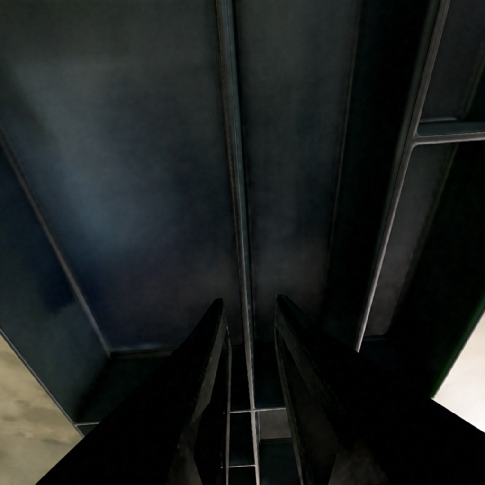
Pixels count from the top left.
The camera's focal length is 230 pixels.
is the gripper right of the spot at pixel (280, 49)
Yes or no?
No
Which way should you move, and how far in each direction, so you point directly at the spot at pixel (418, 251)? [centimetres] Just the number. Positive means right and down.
8.7, -1.5
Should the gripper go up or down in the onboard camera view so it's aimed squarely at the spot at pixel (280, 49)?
up
